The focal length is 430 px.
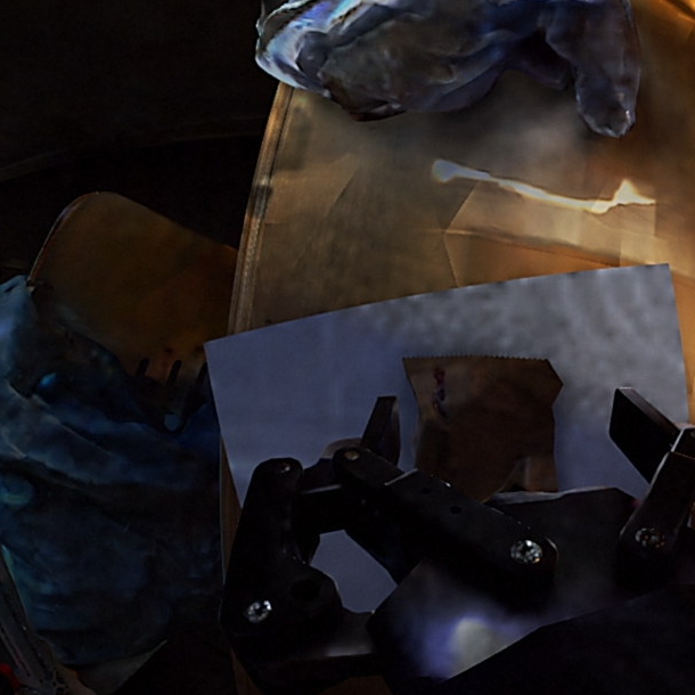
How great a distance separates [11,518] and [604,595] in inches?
13.10

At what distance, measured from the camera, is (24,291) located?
219 mm

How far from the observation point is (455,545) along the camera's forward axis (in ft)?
0.24

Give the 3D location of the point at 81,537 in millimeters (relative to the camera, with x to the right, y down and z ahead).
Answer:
(-204, 126, 259)

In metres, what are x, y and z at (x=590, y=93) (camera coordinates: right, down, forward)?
(0.120, -0.143, 0.180)

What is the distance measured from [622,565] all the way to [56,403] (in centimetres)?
31.3

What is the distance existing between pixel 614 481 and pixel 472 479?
8.7 cm

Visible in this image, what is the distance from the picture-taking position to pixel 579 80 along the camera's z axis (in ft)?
0.58

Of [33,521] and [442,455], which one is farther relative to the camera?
[33,521]

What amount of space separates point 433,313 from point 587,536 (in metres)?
0.16

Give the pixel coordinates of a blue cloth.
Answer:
(75, 487)

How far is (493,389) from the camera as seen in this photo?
7.83 inches

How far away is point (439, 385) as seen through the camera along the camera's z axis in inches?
8.03

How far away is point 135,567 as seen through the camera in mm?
286

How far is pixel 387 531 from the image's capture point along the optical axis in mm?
95

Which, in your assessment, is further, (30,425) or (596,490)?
(30,425)

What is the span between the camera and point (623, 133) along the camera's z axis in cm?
17.9
